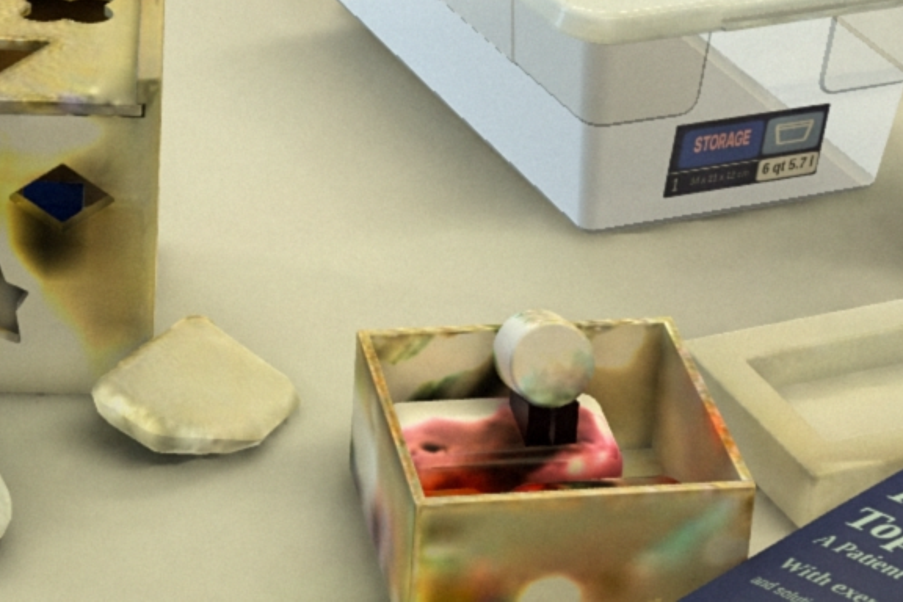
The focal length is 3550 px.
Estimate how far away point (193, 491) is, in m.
1.394
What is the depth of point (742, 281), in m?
1.591
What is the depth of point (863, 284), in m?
1.597
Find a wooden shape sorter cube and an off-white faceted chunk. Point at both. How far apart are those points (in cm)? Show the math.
Wooden shape sorter cube: pixel (21, 72), depth ≈ 142.6 cm
Off-white faceted chunk: pixel (206, 402), depth ≈ 141.3 cm
Offset across the image ≈ 15.1 cm
Depth offset = 142.6 − 141.3 = 1.3 cm
Straight-line distance = √(offset across the image² + depth offset²) = √(15.1² + 1.3²) = 15.2 cm
